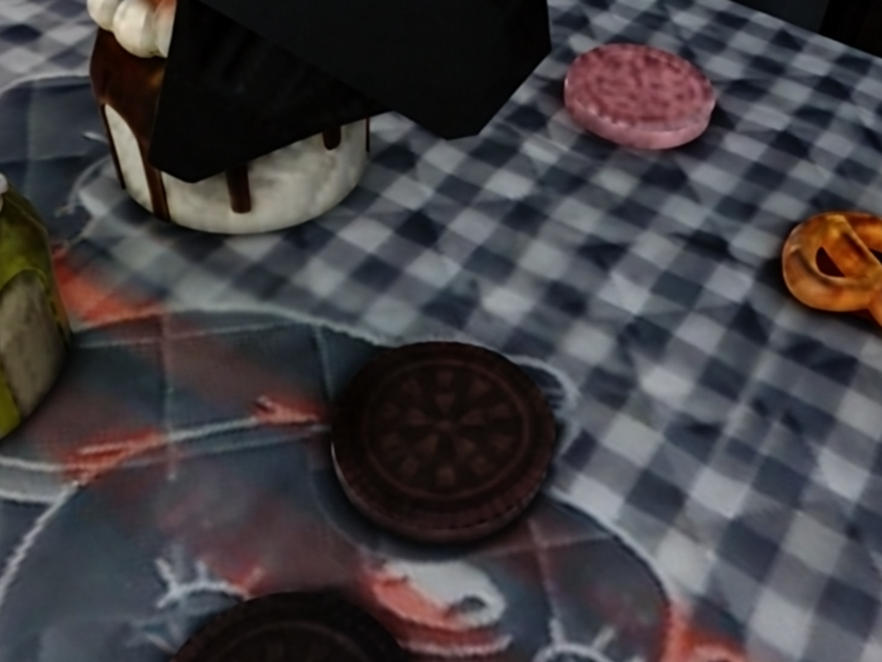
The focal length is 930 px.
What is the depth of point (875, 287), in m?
0.23
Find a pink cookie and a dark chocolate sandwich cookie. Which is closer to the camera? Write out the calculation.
Pink cookie: at (668, 92), depth ≈ 27.9 cm
Dark chocolate sandwich cookie: at (485, 434), depth ≈ 19.2 cm
Comparison: 19.2 < 27.9
Closer: dark chocolate sandwich cookie
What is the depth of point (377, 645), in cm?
16.3
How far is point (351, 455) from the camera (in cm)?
18.6
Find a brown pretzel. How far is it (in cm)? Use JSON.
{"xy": [812, 276], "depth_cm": 22.8}
